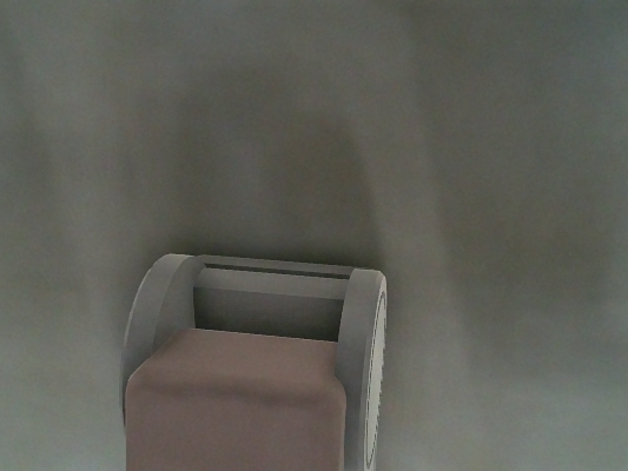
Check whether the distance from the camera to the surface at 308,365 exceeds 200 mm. no
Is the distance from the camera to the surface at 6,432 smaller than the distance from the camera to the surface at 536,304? no
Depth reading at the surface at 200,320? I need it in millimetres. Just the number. 106
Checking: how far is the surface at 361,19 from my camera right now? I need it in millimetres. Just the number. 96
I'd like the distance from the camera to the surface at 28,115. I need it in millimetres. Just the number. 108
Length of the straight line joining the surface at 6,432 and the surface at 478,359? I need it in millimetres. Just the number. 77
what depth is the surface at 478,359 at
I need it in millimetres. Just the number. 112
